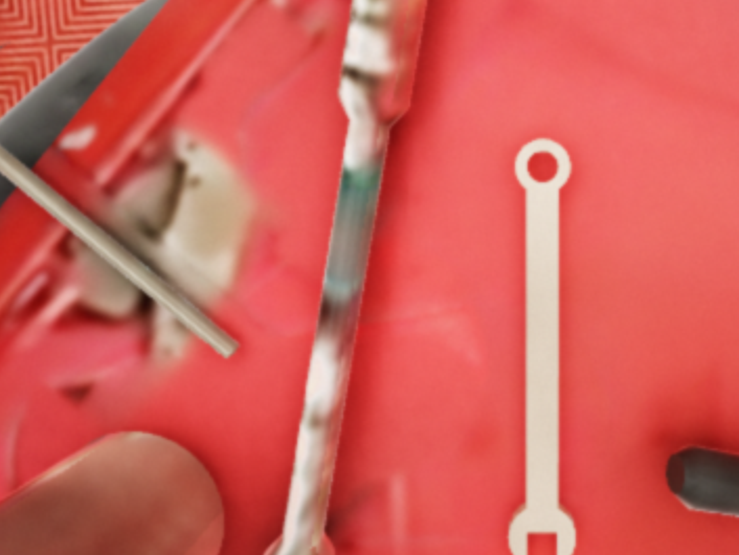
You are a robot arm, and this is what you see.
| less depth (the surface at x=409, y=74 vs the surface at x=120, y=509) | The surface at x=409, y=74. |
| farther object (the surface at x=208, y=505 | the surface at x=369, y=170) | The surface at x=208, y=505. |
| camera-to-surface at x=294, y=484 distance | 7.7 inches. |
